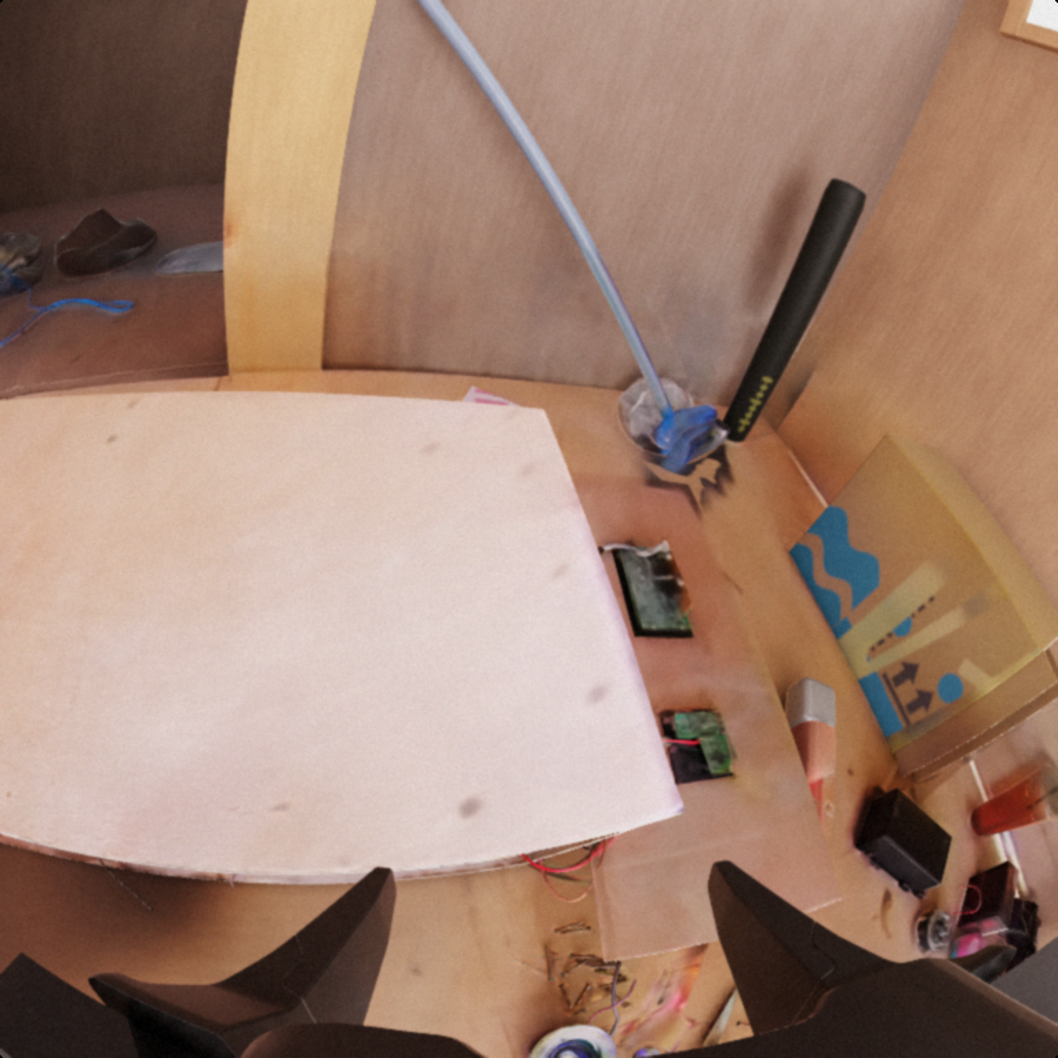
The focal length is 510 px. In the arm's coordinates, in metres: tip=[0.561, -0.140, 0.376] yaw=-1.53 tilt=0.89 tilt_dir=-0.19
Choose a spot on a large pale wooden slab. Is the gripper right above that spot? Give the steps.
Large pale wooden slab: at (247, 728)
Going straight down, the gripper lands at: (428, 898)
Gap right in the image ≈ -0.109 m
Gap up in the image ≈ 0.057 m
Image right, in the arm's axes = (cos(yaw), sin(yaw)) = (cos(-1.53), sin(-1.53)) = (0.041, -0.999)
Image up, in the arm's axes = (-sin(yaw), cos(yaw)) = (0.999, 0.041)
Move = gap right × image right + gap up × image up = -0.109 × (0.041, -0.999) + 0.057 × (0.999, 0.041) = (0.052, 0.111) m
Goal = tip + move = (0.561, -0.140) + (0.052, 0.111) = (0.613, -0.029) m
Distance to move = √(0.052² + 0.111²) = 0.123 m
Lined up (within 0.02 m)? 0.123 ≥ 0.02, so no
